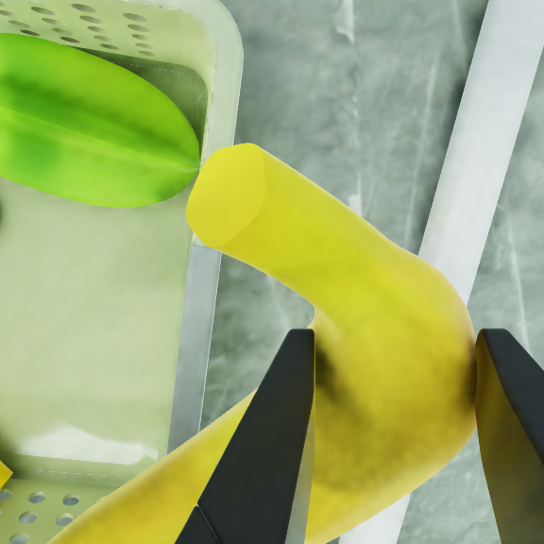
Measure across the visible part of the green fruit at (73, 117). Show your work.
Actual size ≈ 5.0 cm
Opposite edges: (48, 193), (94, 55)
Size in pixels = √((94 − 48)² + (193 − 55)²) = 145 px
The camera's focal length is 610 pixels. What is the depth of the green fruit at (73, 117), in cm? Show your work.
Distance from the camera = focal length × actual size ÷ size in pixels = 610 × 5.0 ÷ 145 = 21.0 cm
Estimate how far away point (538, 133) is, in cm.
26.6
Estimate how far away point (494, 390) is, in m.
0.088
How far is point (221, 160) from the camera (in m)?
0.063
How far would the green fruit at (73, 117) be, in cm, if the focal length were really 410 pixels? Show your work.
Distance from the camera = focal length × actual size ÷ size in pixels = 410 × 5.0 ÷ 145 = 14.1 cm
